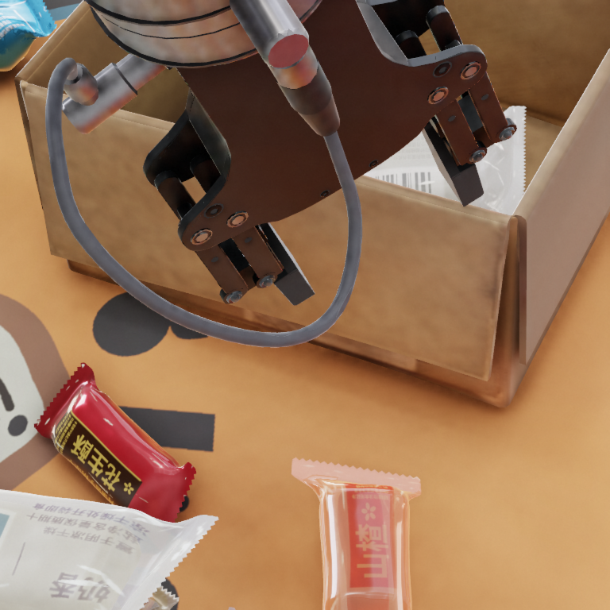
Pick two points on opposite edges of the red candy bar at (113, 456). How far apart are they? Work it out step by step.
Actual span ≈ 2.6 cm
Endpoints: (90, 482), (141, 428)
Span in the image = √((141 - 90)² + (482 - 428)²) = 74 px
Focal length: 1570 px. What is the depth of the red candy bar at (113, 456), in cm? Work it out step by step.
Distance from the camera = focal length · actual span / span in the image = 1570 · 2.6 / 74 = 55.2 cm
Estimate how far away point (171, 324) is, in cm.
60.5
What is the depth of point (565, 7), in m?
0.606
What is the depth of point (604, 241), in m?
0.621
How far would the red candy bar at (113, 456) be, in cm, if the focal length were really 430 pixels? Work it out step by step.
Distance from the camera = focal length · actual span / span in the image = 430 · 2.6 / 74 = 15.1 cm
